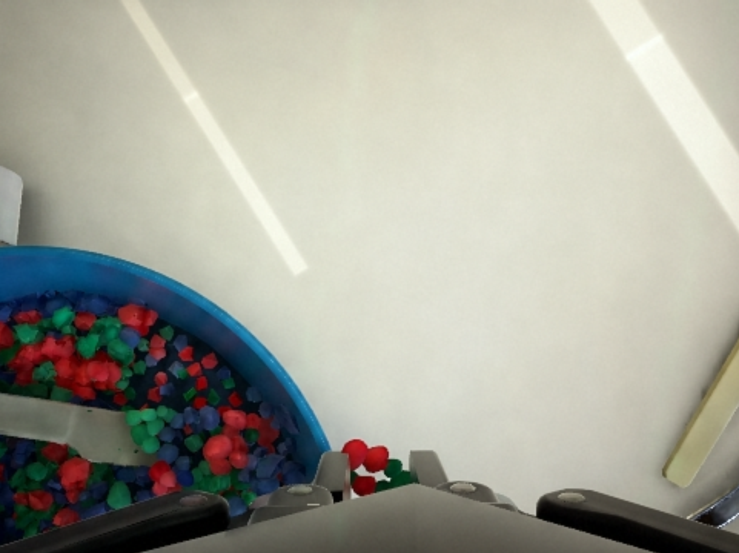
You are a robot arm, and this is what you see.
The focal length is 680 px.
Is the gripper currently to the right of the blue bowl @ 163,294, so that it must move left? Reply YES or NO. YES
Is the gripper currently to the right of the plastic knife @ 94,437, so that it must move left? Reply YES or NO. YES
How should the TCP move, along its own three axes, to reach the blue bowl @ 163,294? 60 mm left, then 49 mm up, then 22 mm forward
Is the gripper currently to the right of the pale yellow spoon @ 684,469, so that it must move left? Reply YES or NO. NO
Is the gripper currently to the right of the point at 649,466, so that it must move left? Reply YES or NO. NO
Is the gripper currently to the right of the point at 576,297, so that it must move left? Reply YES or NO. NO
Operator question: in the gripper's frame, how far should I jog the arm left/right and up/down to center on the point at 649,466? 99 mm right, then 13 mm down
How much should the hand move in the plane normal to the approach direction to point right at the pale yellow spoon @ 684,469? 110 mm right, then 13 mm down
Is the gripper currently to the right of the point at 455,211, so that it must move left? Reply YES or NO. NO
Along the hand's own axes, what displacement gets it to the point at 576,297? 73 mm right, then 48 mm up, then 79 mm forward
